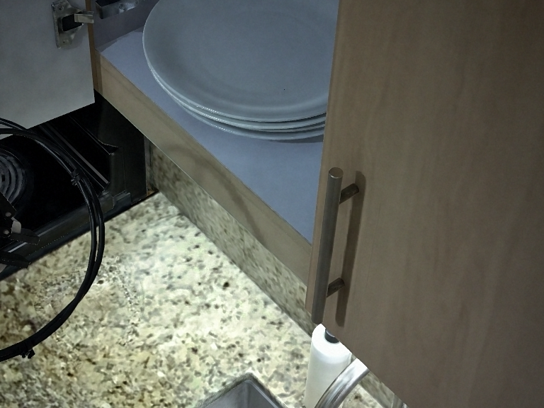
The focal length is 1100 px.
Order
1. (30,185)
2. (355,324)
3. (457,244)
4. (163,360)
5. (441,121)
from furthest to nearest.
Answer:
(30,185) > (163,360) > (355,324) > (457,244) > (441,121)

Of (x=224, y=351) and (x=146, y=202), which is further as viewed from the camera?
(x=146, y=202)

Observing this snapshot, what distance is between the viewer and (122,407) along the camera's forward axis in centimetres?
170.3

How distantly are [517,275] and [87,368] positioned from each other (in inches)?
41.82

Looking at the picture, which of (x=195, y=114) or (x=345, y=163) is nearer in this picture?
(x=345, y=163)

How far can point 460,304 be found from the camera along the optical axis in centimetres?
89.7

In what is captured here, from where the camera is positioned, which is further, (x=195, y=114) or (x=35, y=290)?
(x=35, y=290)

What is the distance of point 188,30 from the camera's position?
1243mm

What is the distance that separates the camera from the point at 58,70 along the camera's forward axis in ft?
4.08

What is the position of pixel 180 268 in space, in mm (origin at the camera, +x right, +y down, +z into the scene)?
(-157, 110, 1895)

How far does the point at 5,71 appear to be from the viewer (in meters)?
1.20

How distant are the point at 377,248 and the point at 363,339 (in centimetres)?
13.2

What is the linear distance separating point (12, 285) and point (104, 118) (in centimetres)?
32.5

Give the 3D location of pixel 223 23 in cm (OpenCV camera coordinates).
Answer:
(-5.5, -20.7, 126.0)

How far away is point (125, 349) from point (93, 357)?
0.174 feet

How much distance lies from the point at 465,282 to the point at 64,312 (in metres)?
0.33

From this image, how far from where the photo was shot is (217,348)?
5.859 ft

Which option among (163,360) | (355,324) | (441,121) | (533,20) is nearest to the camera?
(533,20)

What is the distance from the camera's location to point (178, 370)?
5.754ft

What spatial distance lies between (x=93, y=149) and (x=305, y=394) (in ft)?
1.85

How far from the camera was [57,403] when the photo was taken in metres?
1.70

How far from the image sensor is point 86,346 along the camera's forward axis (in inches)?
69.92

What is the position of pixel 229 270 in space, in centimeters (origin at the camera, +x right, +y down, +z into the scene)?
(-7.2, 11.4, 189.7)
